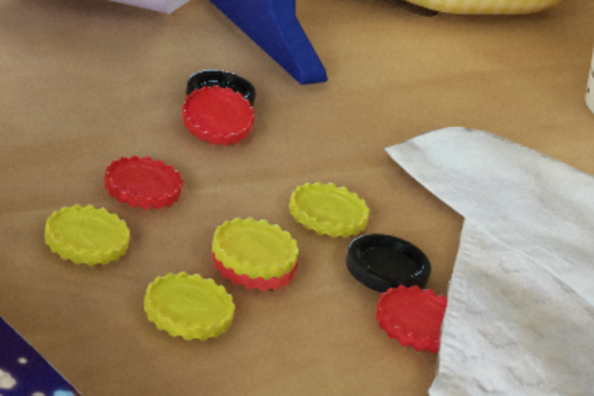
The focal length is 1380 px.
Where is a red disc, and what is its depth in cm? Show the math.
Location: (158, 192)
Endpoints: (105, 174), (182, 191)
Apparent size = √((182 − 105)² + (191 − 174)²) = 79 px
Actual size ≈ 3.1 cm
Depth = focal length × actual size / apparent size = 1380 × 3.1 / 79 = 54.2 cm
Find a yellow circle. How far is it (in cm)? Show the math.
Location: (85, 234)
Endpoints: (45, 235), (129, 235)
Apparent size = 129 − 45 = 84 px
Actual size ≈ 3.2 cm
Depth = focal length × actual size / apparent size = 1380 × 3.2 / 84 = 52.6 cm
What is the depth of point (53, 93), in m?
0.616
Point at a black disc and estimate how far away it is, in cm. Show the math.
Location: (376, 265)
Endpoints: (346, 262), (431, 262)
Apparent size = 431 − 346 = 85 px
Actual size ≈ 3.3 cm
Depth = focal length × actual size / apparent size = 1380 × 3.3 / 85 = 53.6 cm
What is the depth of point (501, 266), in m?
0.531
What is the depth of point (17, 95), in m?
0.610
